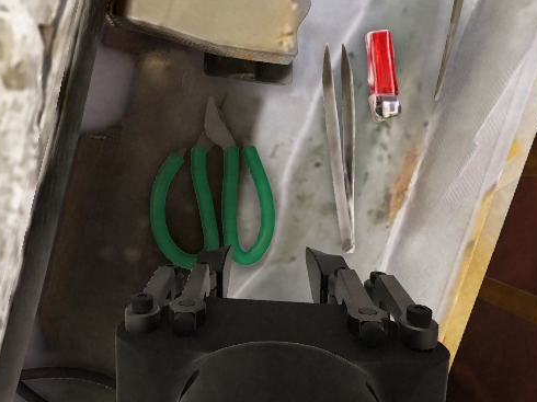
**Question:** Which way, up or down in the wrist camera picture, should the jaws move so they point straight at the red lighter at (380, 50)? Use a full sentence.
**Answer:** From the wrist cam's viewpoint, getting the tool on the red lighter means going up.

**Question:** Which way, up or down in the wrist camera picture, should the jaws move so they point straight at the spot at (376, 50)? Use a full sentence.
**Answer:** From the wrist cam's viewpoint, getting the tool on the spot at (376, 50) means going up.

**Question:** Which way, up or down in the wrist camera picture, should the jaws move so they point straight at the flat file? Use a full sentence.
**Answer:** From the wrist cam's viewpoint, getting the tool on the flat file means going up.

